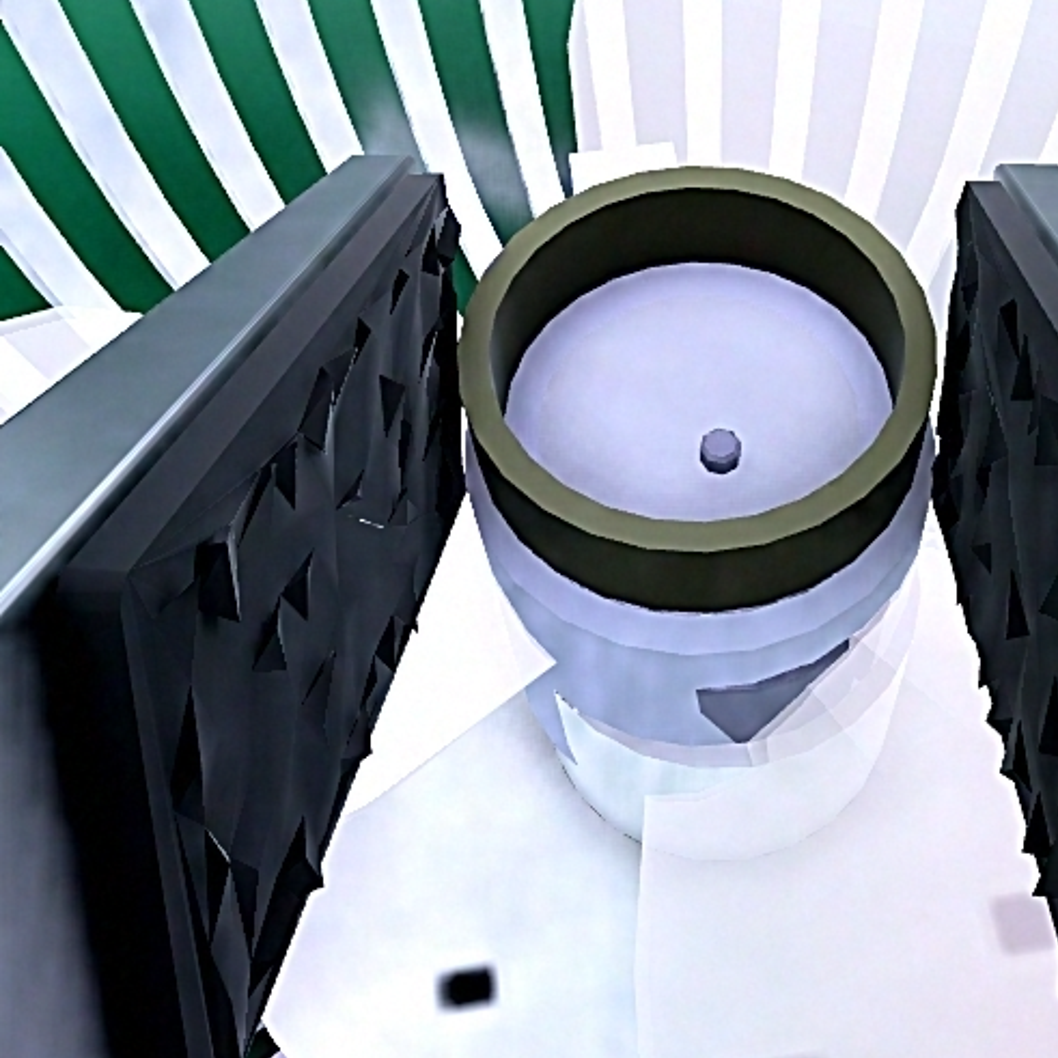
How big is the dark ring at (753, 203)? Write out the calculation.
Physical size ≈ 2.8 cm
Edges: (459, 390), (934, 390)
Apparent size = 934 - 459 = 475 px
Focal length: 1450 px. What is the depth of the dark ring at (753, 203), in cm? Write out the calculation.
Depth = focal length * physical size / apparent size = 1450 * 2.8 / 475 = 8.5 cm
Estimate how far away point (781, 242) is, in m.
0.096
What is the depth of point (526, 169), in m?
0.157
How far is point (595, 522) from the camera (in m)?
0.080
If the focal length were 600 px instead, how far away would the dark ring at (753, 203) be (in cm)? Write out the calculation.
Depth = focal length * physical size / apparent size = 600 * 2.8 / 475 = 3.5 cm
